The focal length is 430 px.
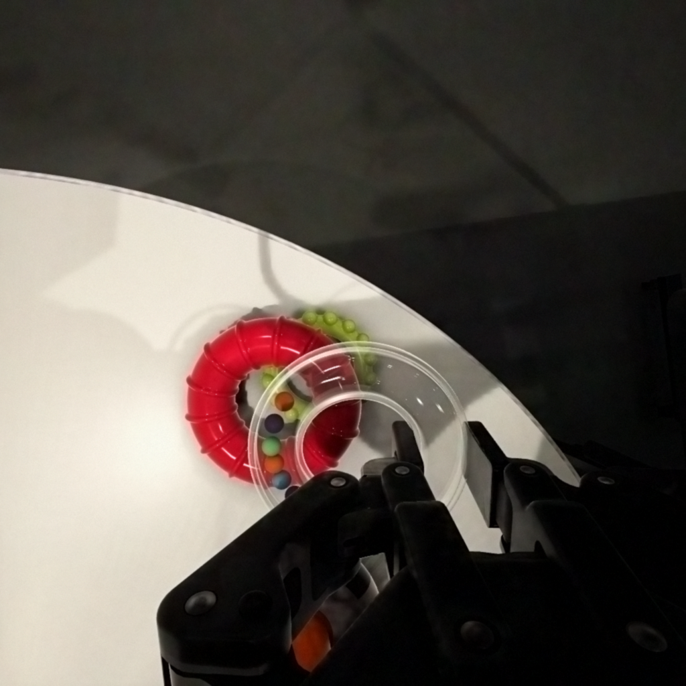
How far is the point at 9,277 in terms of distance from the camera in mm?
227

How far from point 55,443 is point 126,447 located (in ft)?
0.121

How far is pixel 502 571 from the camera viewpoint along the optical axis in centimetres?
8.6

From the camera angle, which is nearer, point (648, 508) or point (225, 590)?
point (225, 590)

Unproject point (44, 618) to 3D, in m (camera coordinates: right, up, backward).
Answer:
(-0.167, -0.154, -0.240)

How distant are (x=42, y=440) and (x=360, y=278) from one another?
19.9 cm

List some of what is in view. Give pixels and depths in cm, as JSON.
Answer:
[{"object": "red ring", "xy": [234, 354], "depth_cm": 21.4}]

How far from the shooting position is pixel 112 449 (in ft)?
0.789

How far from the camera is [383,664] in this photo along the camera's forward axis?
67mm

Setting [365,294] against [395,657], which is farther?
[365,294]

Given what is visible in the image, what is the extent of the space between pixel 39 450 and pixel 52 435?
0.035 feet

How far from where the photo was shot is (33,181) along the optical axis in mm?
227

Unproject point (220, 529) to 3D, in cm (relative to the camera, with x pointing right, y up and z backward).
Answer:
(-7.2, -11.0, -25.3)

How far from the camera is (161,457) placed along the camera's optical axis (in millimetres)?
245

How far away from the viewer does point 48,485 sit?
0.236 meters

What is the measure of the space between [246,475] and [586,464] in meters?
0.409

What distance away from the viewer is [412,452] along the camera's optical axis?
13.7 centimetres

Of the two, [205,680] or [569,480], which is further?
[569,480]
